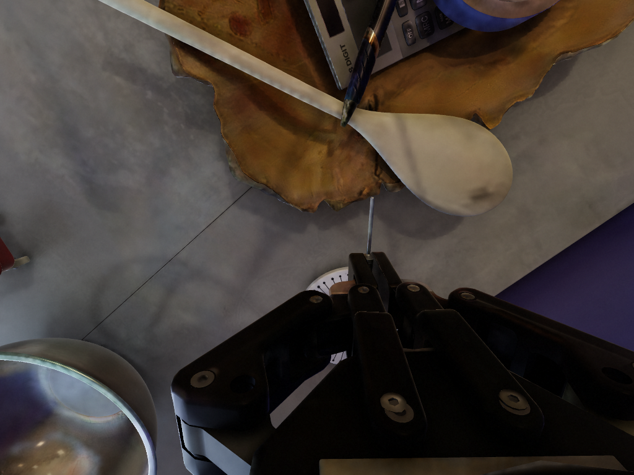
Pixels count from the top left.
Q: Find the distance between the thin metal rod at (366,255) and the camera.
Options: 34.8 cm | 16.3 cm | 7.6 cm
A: 16.3 cm
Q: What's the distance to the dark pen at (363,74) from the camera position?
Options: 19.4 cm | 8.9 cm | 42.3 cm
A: 19.4 cm
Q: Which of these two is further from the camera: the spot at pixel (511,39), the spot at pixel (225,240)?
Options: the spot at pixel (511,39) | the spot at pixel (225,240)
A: the spot at pixel (225,240)
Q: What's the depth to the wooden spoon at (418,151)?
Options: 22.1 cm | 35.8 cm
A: 22.1 cm
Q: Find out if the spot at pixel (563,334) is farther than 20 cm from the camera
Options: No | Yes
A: No
